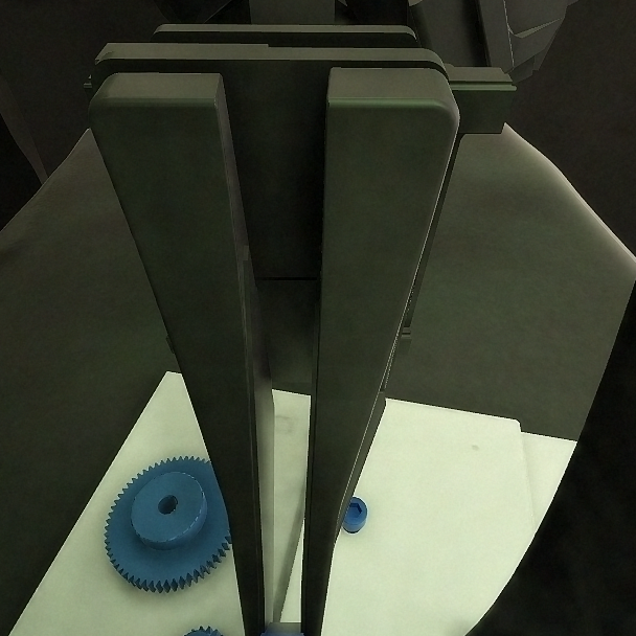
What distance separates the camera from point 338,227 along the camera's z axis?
7.8 cm

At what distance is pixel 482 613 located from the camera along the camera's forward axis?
0.18 metres

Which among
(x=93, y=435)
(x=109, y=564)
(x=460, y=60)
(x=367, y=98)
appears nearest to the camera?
(x=367, y=98)

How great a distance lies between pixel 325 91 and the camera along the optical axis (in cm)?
7.6

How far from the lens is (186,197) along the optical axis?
0.07m

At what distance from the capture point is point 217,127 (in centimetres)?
6.8

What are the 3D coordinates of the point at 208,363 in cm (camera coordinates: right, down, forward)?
(-2.2, 0.9, 8.7)

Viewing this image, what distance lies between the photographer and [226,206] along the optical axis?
0.249ft

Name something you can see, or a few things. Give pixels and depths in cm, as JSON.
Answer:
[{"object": "large blue gear", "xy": [142, 528], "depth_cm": 19.5}]

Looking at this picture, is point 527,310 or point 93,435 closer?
point 93,435

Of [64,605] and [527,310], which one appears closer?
[64,605]

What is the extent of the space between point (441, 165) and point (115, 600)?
0.727 ft

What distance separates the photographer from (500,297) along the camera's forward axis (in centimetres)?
35.3

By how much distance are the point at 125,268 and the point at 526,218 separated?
0.39m

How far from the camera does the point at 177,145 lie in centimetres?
7.0

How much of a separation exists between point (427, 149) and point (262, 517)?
7.8 centimetres

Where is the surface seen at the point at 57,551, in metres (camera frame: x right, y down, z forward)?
(-0.128, 0.115, 0.214)

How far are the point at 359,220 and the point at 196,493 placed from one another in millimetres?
177
